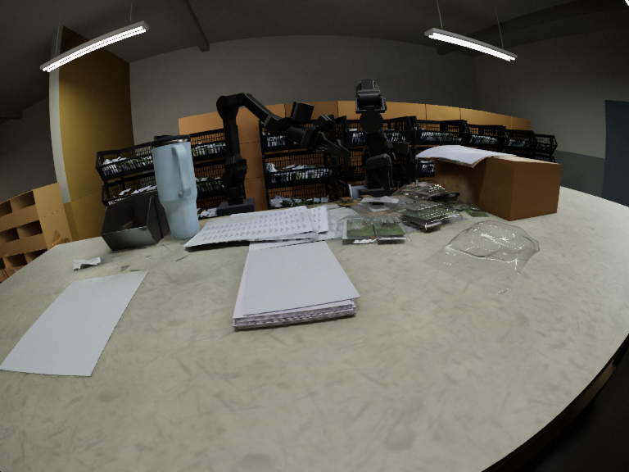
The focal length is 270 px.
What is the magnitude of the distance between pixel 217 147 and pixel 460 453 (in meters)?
2.056

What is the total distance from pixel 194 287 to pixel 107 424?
0.871 ft

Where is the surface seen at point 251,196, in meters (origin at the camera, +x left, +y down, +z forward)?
(0.566, -0.359, 2.386)

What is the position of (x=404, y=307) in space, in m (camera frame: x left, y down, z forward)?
(-0.111, 0.089, 0.316)

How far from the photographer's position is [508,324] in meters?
0.248

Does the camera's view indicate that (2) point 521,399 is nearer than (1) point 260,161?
Yes

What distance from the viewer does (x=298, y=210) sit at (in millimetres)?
731

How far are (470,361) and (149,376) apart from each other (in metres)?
0.324

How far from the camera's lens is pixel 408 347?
0.249m

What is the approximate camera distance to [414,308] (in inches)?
12.26

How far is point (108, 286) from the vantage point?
0.406 metres

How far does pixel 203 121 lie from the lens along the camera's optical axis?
208.6cm

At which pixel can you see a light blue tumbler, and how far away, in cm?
(178, 179), 57.8 cm

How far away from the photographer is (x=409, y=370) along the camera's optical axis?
0.722 feet

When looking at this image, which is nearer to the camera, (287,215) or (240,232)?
(240,232)

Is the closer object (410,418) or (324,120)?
(410,418)

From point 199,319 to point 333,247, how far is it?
0.286 meters

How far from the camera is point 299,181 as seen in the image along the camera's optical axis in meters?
2.062
